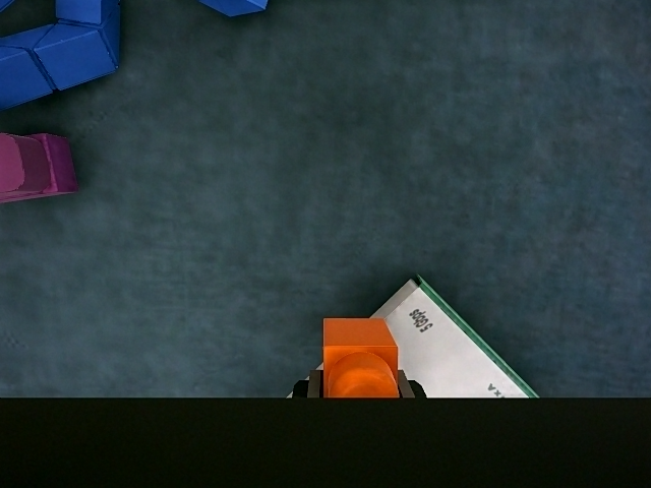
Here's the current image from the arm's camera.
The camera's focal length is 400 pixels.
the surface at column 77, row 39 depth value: 8.0 in
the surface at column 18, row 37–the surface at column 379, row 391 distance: 9.3 in
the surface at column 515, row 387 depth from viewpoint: 8.9 in
